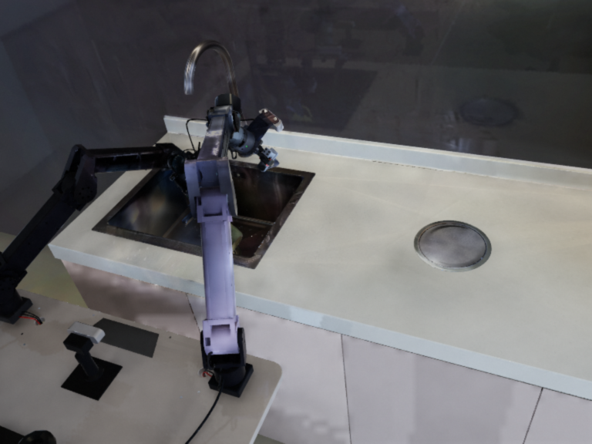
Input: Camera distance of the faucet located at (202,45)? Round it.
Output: 132cm
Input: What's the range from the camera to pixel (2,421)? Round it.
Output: 107cm
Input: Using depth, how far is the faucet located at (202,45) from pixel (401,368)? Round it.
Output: 90cm
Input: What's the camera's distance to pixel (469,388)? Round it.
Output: 110cm
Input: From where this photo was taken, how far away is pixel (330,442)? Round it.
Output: 152cm
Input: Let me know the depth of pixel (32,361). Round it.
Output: 118cm
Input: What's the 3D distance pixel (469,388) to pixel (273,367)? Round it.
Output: 41cm
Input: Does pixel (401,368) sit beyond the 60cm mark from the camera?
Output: yes
